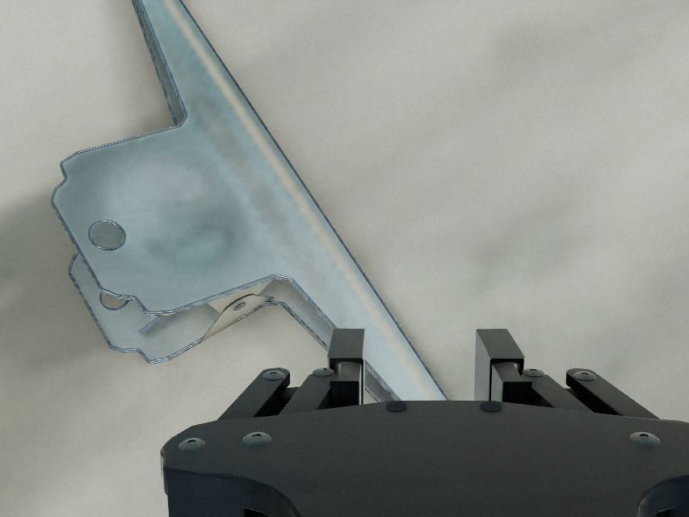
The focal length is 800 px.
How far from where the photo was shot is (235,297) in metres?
0.22

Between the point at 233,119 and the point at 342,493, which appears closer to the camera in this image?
the point at 342,493

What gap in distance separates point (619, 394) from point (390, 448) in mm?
56

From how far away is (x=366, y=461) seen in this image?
0.383 feet

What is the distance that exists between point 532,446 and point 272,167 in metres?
0.15

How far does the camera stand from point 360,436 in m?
0.12

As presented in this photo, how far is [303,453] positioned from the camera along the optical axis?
0.392 feet

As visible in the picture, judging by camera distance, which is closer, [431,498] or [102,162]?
[431,498]

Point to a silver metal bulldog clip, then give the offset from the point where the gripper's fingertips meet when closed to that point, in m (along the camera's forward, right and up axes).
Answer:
[224, 181], offset (0.047, -0.053, 0.048)

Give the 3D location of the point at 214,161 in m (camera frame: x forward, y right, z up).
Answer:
(0.237, -0.038, 0.029)

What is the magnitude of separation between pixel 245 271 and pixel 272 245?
0.01 metres

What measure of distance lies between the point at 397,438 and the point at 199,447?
3.0 cm

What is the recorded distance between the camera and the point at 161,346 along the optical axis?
242 millimetres

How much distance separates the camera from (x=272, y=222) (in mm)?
235

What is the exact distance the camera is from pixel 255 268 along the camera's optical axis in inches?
8.79

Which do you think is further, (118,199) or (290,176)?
(290,176)

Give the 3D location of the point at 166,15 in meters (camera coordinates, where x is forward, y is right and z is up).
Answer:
(0.263, -0.058, 0.079)

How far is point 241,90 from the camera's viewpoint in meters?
0.26
